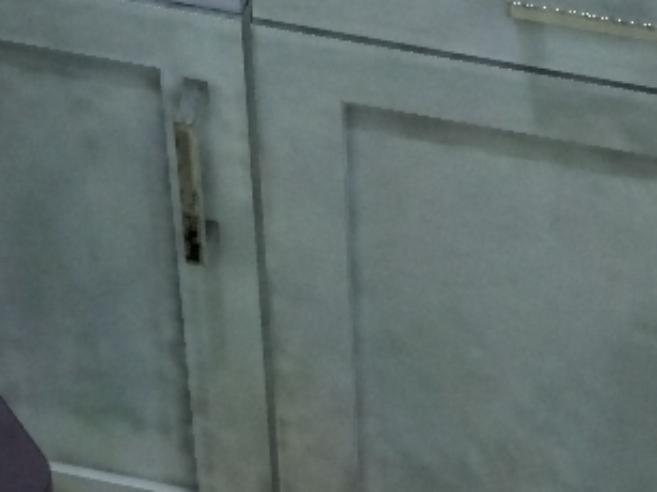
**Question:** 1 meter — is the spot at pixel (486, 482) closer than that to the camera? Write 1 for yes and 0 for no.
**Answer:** 0

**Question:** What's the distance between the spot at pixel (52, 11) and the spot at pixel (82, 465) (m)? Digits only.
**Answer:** 0.49

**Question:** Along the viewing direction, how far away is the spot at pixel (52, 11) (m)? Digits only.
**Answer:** 2.24

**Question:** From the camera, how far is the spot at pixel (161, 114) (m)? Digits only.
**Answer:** 2.30

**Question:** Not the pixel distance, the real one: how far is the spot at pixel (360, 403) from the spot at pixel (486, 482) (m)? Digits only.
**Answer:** 0.11

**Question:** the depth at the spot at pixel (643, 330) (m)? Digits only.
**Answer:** 2.34

